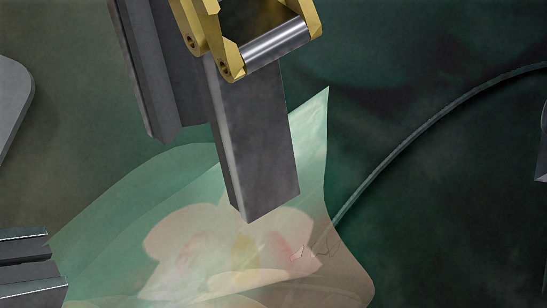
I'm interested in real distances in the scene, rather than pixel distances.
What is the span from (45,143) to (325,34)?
0.32m

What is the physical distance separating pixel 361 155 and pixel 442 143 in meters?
0.09

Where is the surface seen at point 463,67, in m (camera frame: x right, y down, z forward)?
(0.200, -0.091, 1.504)

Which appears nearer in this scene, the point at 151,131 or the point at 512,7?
the point at 151,131

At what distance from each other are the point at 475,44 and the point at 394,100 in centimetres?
10.4

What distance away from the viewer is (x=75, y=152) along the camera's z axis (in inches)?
60.51

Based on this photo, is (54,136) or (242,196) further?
(54,136)

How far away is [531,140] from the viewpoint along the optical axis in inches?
58.18

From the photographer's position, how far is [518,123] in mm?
1483

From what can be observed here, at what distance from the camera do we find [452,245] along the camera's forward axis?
1.46 meters

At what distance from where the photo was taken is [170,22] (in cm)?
49.0

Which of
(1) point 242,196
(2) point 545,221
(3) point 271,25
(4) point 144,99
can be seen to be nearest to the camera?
(3) point 271,25

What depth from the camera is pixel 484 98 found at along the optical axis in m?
1.49

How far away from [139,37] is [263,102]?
60mm

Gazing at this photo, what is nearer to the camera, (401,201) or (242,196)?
(242,196)

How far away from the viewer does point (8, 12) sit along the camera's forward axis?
1583 millimetres

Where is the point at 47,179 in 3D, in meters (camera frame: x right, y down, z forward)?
(-0.241, 0.028, 1.534)

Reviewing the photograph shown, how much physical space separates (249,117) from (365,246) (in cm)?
103.8

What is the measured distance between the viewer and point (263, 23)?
0.41 m

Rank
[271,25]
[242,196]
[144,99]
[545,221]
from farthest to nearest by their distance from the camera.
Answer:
1. [545,221]
2. [144,99]
3. [242,196]
4. [271,25]

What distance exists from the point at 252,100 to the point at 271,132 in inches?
0.65

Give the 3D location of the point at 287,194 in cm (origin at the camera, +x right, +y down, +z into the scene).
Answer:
(0.5, 1.4, 47.7)

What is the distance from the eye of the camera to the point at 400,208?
1.48 metres
